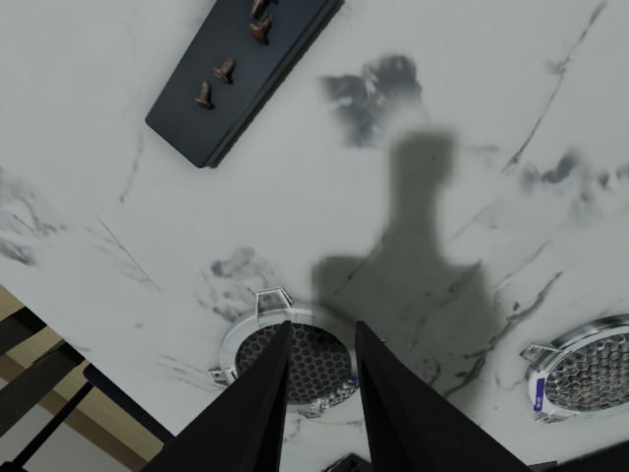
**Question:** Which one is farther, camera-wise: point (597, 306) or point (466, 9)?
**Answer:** point (597, 306)

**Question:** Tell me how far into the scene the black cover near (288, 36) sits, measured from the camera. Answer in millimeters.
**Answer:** 98

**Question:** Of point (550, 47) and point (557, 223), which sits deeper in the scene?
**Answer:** point (557, 223)

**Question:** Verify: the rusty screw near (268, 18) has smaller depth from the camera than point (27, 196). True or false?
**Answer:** True.

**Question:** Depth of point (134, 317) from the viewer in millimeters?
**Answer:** 171

